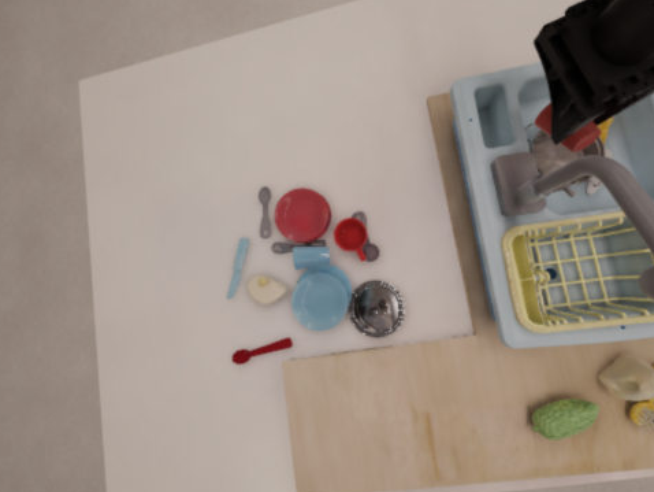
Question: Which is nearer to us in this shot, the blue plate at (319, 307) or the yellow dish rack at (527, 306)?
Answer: yellow dish rack

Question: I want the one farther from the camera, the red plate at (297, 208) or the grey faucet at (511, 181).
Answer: red plate

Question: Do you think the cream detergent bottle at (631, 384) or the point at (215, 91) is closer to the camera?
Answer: cream detergent bottle at (631, 384)

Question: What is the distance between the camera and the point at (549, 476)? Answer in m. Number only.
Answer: 0.427

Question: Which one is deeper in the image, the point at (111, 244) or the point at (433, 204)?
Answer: point at (111, 244)

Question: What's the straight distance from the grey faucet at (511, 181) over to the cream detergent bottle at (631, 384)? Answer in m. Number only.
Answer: 0.326

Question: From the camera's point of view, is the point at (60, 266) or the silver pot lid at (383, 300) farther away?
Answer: point at (60, 266)

